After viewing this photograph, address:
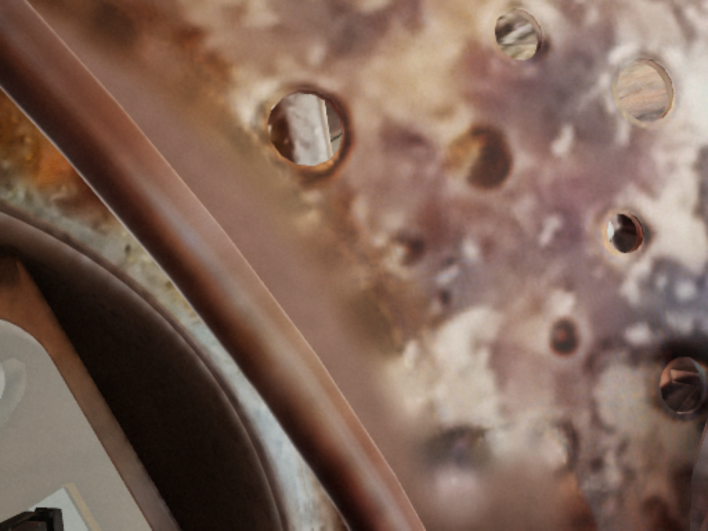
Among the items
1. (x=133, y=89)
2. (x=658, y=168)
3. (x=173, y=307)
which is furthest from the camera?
(x=173, y=307)

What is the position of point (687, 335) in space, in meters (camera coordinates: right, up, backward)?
(0.058, -0.012, -0.112)

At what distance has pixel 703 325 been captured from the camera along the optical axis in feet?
0.37

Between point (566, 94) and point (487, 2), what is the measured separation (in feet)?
0.07

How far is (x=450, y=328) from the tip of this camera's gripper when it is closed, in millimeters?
36

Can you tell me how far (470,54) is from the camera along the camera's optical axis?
0.10 meters

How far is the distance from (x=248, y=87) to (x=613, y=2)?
6.6 cm

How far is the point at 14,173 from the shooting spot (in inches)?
10.99

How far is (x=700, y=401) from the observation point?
0.368ft

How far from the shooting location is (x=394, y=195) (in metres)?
0.10

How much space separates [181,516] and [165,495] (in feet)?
0.06

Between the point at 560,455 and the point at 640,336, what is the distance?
25 mm

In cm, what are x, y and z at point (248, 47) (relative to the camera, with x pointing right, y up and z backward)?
(-1.6, 3.2, -9.6)

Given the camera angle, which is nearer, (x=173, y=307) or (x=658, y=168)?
(x=658, y=168)

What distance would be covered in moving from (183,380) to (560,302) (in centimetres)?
31.1

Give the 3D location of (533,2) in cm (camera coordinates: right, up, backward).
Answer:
(3.0, 4.4, -10.9)

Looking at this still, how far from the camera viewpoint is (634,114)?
99.4 centimetres

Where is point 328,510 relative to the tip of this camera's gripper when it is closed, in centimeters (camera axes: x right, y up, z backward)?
(-1.4, -7.0, -20.4)

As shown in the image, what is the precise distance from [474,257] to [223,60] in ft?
0.16

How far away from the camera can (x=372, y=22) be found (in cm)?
10.2

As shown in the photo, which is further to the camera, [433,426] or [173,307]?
[173,307]

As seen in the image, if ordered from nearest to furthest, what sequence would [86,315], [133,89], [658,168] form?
1. [133,89]
2. [658,168]
3. [86,315]

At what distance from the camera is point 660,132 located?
0.372ft

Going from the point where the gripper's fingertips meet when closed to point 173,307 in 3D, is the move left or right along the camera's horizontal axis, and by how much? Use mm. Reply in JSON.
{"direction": "left", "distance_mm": 83}

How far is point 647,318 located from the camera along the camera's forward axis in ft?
0.36

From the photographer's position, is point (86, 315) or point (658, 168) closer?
point (658, 168)

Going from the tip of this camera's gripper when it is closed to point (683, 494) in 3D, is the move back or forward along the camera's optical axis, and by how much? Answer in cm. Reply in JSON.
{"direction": "forward", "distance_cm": 1.8}
